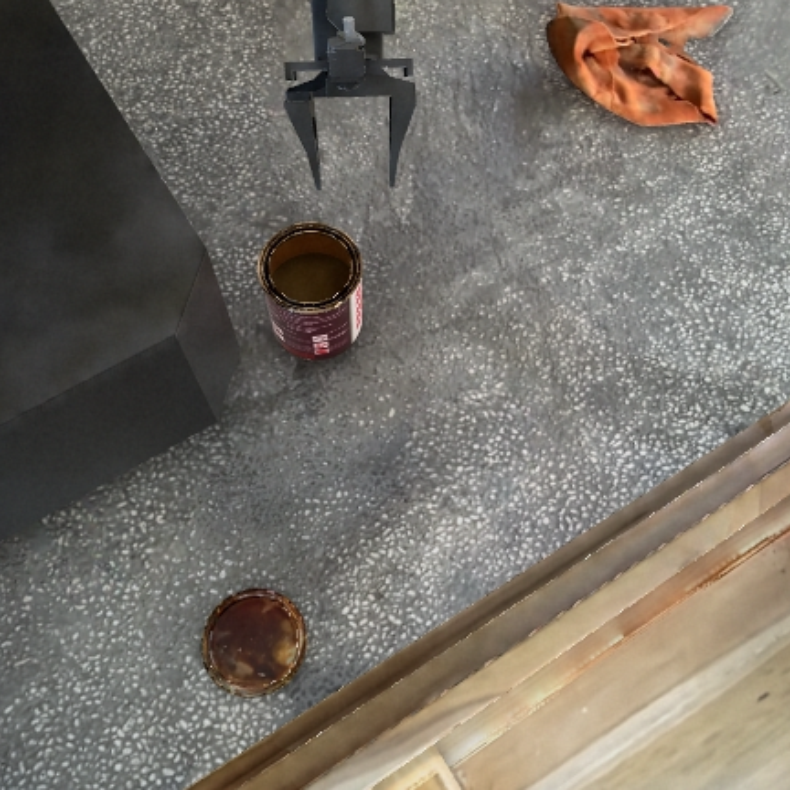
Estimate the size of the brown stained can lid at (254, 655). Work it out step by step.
True size ≈ 10.8 cm
Endpoints: (254, 587), (254, 698)
Apparent size = 698 - 587 = 111 px
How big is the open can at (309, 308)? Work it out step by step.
True size ≈ 15.8 cm
Endpoints: (309, 221), (309, 360)
Apparent size = 360 - 221 = 139 px
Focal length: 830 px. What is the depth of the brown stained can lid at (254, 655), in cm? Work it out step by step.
Distance from the camera = focal length · true size / apparent size = 830 · 10.8 / 111 = 80.8 cm
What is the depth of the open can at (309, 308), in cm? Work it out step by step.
Distance from the camera = focal length · true size / apparent size = 830 · 15.8 / 139 = 94.3 cm
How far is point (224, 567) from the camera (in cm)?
87.2
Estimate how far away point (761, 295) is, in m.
1.02
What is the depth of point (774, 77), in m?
1.14
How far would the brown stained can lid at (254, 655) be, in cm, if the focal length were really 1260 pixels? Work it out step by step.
Distance from the camera = focal length · true size / apparent size = 1260 · 10.8 / 111 = 122.6 cm
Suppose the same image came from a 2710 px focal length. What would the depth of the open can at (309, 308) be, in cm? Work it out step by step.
Distance from the camera = focal length · true size / apparent size = 2710 · 15.8 / 139 = 308.0 cm
